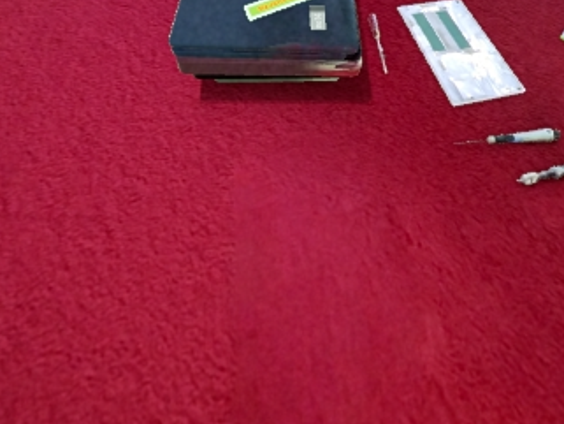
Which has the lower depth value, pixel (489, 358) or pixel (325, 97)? Pixel (489, 358) is nearer the lens.
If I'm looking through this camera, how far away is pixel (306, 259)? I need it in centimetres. Maybe 47.6 cm.
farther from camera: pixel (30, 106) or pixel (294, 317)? I'd go with pixel (30, 106).
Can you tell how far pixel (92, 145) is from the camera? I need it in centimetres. Close to 52.9 cm.
